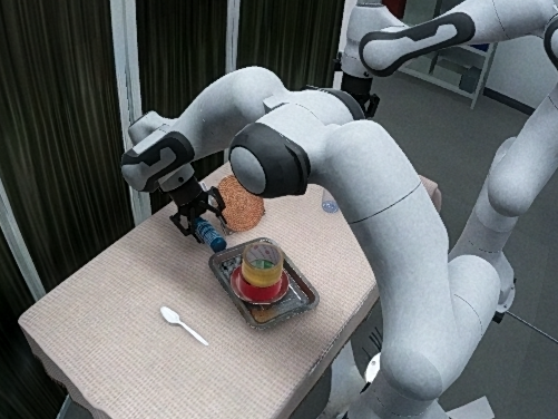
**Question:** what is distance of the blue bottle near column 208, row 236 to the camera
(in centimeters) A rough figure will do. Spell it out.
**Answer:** one hundred eleven centimetres

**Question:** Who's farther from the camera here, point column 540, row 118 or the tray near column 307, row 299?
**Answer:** the tray near column 307, row 299

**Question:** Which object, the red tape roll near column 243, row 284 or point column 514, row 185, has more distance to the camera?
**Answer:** the red tape roll near column 243, row 284

